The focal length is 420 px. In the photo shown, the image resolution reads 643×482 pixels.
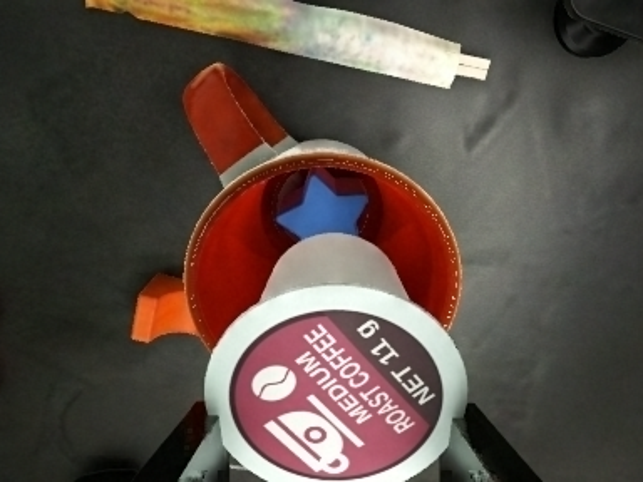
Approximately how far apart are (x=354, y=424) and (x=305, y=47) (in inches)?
7.28

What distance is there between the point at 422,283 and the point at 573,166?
140 millimetres

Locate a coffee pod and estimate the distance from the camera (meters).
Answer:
[315,350], 0.076 meters

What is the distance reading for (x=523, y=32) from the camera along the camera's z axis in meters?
0.211

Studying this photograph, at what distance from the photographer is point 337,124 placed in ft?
0.740

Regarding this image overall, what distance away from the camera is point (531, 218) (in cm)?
24.4

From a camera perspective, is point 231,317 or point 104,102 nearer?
point 231,317

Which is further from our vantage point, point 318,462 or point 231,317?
point 231,317

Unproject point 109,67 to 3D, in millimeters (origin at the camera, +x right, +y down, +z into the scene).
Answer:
(-107, -88, 216)

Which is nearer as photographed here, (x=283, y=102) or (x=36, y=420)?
(x=283, y=102)

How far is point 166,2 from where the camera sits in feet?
0.661

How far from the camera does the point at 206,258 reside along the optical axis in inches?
5.51

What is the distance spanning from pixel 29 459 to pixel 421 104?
355 millimetres

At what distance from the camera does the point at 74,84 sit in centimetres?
21.9

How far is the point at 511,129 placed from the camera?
227 millimetres

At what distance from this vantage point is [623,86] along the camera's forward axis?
21.9cm

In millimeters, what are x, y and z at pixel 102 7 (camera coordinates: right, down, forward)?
(-106, -113, 206)

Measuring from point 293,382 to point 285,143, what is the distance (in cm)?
14.8
